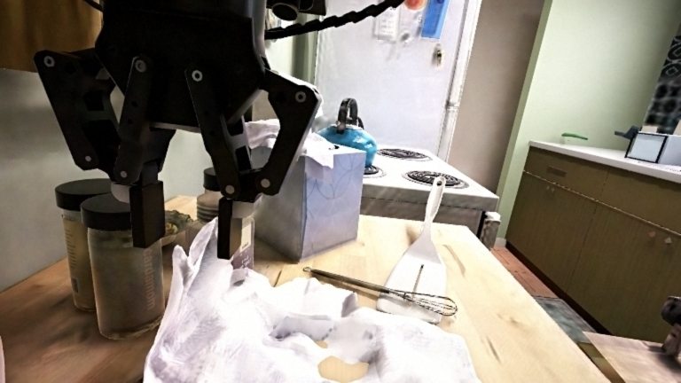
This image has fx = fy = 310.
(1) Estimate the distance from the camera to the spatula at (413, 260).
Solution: 42 cm.
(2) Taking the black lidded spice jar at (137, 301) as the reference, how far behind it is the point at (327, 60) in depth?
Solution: Around 123 cm, I think.
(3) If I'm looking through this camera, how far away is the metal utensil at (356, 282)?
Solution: Approximately 34 cm.
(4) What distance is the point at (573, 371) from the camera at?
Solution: 26 cm, roughly.
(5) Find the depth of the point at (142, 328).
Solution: Roughly 25 cm from the viewpoint.
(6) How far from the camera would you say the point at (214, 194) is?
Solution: Somewhere near 28 cm.
